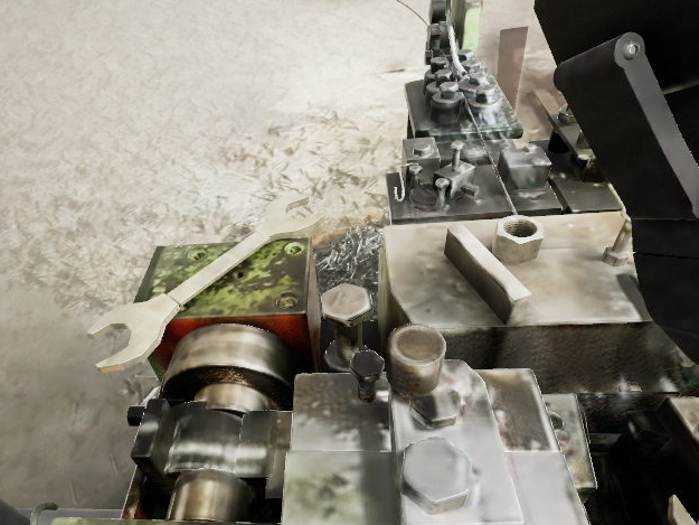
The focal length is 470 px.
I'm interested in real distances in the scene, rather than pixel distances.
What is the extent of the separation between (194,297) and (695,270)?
0.311 m

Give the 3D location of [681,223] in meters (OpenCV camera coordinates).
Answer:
(0.095, -0.010, 0.151)

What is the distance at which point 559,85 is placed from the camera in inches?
5.98

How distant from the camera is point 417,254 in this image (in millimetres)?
323

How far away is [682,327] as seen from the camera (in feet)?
0.537

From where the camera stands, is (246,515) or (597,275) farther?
(597,275)

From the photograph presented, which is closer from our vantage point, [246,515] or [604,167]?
[604,167]

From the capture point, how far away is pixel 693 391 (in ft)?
1.035

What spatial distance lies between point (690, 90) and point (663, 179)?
0.103 ft

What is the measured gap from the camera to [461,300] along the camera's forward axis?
0.289 m

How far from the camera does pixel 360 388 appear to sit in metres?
0.204

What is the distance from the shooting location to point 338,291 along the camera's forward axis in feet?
0.936

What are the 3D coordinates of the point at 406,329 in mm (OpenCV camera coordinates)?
(20, 27, 178)

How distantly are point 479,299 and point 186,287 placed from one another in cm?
21.9

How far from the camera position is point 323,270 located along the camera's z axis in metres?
1.504

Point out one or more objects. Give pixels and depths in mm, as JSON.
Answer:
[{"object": "large open-end wrench", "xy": [139, 324], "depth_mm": 329}, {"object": "grey hex nut", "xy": [513, 245], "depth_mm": 303}, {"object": "rectangular steel bar", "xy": [463, 254], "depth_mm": 296}]

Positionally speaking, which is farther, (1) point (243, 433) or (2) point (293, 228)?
(2) point (293, 228)

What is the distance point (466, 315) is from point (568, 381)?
0.088 m
